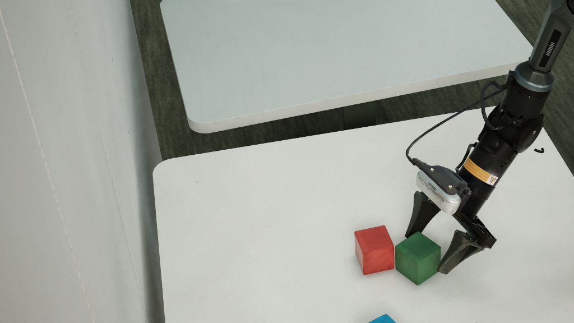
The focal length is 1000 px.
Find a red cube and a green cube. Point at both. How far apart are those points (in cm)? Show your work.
Red cube: at (372, 258), depth: about 150.8 cm
Green cube: at (420, 264), depth: about 147.7 cm
Difference across the image: about 6.9 cm
Depth difference = 150.8 - 147.7 = 3.1 cm
Distance = sqrt(difference across the image^2 + depth difference^2) = sqrt(6.9^2 + 3.1^2) = 7.6 cm
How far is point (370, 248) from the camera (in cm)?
150.1
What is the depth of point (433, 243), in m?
1.497
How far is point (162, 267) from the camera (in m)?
1.576
